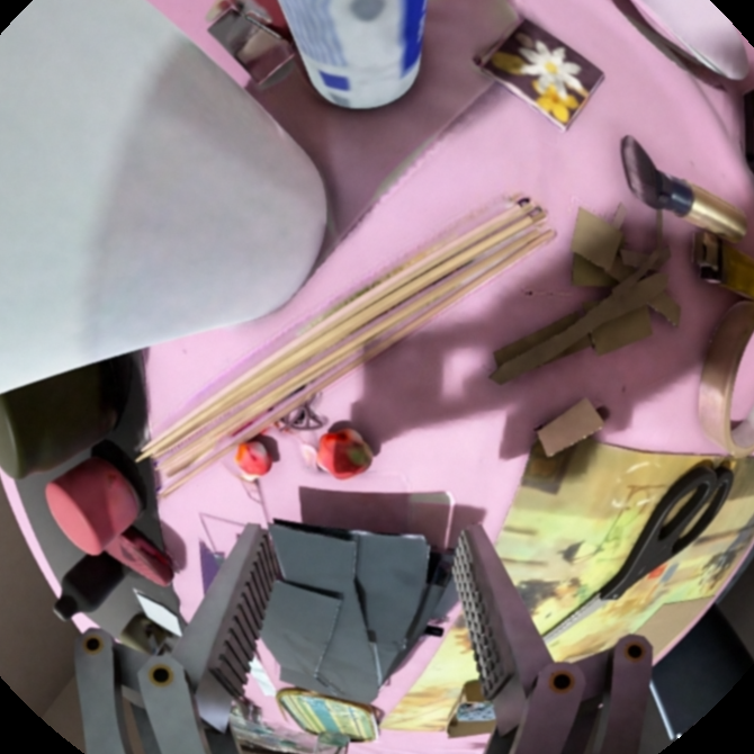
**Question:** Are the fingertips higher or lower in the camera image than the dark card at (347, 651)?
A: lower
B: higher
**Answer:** B

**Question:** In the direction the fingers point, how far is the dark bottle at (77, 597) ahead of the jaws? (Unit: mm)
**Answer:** 8 mm.

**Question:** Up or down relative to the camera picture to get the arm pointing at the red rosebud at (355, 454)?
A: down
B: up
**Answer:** B

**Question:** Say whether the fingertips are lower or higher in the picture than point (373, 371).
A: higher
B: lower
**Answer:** B

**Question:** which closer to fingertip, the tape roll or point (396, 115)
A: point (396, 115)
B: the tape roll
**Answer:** A

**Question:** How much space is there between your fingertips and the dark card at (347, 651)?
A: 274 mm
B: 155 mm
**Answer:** B

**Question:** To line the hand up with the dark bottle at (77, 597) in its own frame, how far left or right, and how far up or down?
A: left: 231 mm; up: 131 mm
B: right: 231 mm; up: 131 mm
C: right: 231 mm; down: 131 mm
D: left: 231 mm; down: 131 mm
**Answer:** D

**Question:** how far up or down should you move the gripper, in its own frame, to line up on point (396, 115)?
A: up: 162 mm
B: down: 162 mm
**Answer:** A

